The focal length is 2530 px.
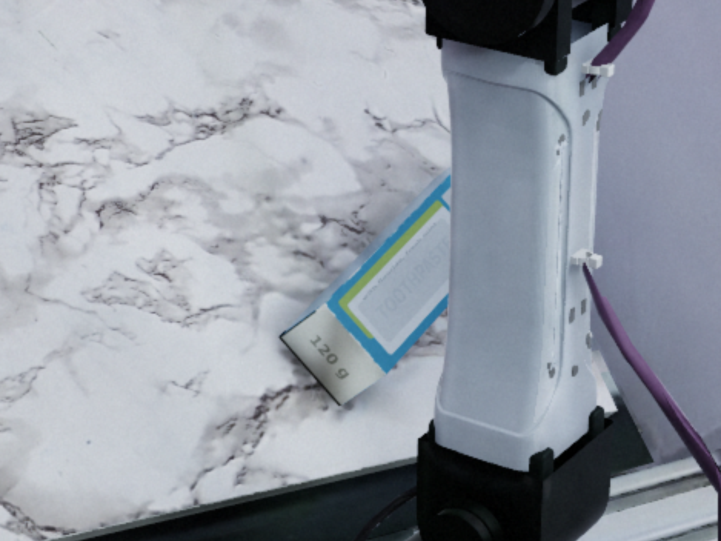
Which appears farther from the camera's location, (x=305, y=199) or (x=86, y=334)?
(x=305, y=199)

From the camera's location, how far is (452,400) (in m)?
1.108

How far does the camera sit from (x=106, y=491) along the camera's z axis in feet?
3.826

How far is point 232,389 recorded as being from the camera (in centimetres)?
124.5

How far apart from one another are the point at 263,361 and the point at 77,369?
114 mm

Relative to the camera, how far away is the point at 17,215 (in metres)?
1.213

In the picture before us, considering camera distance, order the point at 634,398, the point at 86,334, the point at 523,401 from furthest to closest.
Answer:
the point at 634,398
the point at 86,334
the point at 523,401

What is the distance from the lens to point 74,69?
128.3 centimetres

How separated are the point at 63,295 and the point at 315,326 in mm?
133

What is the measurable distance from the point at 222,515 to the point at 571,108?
30.5cm

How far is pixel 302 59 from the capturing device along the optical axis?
4.579ft

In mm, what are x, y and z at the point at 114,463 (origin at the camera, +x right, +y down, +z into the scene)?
(-114, 90, 1177)

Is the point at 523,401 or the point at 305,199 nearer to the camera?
the point at 523,401

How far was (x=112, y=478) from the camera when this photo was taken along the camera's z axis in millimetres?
1172

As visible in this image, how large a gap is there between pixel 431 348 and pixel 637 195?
19.9 centimetres

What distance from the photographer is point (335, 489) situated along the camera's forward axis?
4.202 feet

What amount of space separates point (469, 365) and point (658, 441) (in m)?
0.419

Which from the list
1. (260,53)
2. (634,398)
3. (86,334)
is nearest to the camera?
(86,334)

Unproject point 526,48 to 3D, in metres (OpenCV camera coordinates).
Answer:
(0.067, -0.089, 1.015)

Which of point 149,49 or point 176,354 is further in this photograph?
point 149,49

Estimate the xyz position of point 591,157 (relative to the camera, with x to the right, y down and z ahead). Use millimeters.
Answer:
(97, -48, 1065)

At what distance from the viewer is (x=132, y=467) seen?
1.182 meters

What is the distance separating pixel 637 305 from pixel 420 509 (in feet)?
1.279
